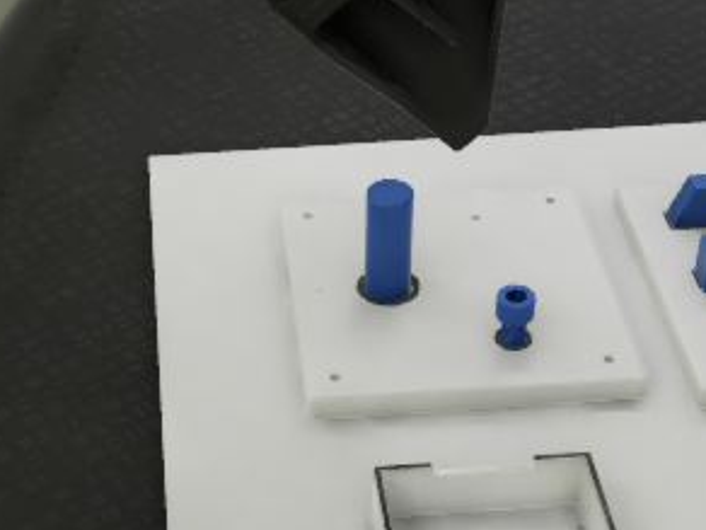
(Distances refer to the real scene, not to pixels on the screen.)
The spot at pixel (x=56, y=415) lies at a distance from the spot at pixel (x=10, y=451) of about 2.2 cm.
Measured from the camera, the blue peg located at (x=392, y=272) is 59.7 cm away.
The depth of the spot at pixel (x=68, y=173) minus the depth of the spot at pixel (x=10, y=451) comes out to 12.6 cm.
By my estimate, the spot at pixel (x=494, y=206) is 64.9 cm from the camera.
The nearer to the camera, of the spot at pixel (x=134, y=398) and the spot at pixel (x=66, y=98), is the spot at pixel (x=134, y=398).
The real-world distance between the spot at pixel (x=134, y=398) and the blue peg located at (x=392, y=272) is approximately 9.7 cm.
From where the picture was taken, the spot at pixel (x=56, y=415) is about 57.8 cm away.
